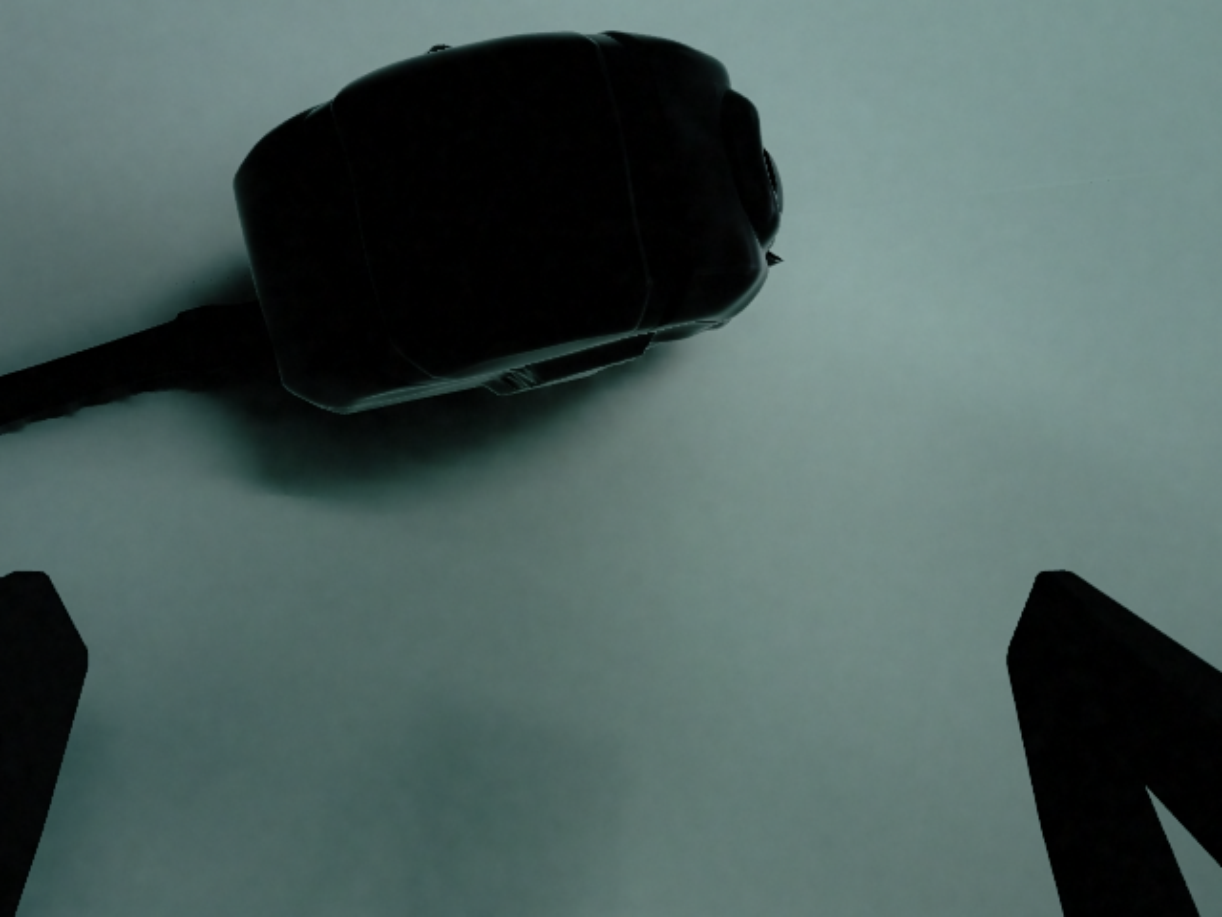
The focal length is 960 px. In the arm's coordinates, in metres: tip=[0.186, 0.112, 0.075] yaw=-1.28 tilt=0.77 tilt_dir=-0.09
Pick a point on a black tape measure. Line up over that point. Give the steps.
Black tape measure: pixel (625, 157)
Where the gripper would land: (401, 545)
Gap right in the picture ≈ 0.017 m
Gap up in the picture ≈ 0.057 m
Picture right, in the arm's axes = (cos(yaw), sin(yaw)) = (cos(-1.28), sin(-1.28)) = (0.287, -0.958)
Picture up, in the arm's axes = (-sin(yaw), cos(yaw)) = (0.958, 0.287)
Move = gap right · picture right + gap up · picture up = 0.017 · (0.287, -0.958) + 0.057 · (0.958, 0.287) = (0.059, 0.000) m
Target = tip + move = (0.186, 0.112) + (0.059, 0.000) = (0.245, 0.112) m
Distance to move = √(0.059² + 0.000²) = 0.059 m
Lined up before moving (within 0.02 m)? 0.059 ≥ 0.02, so no
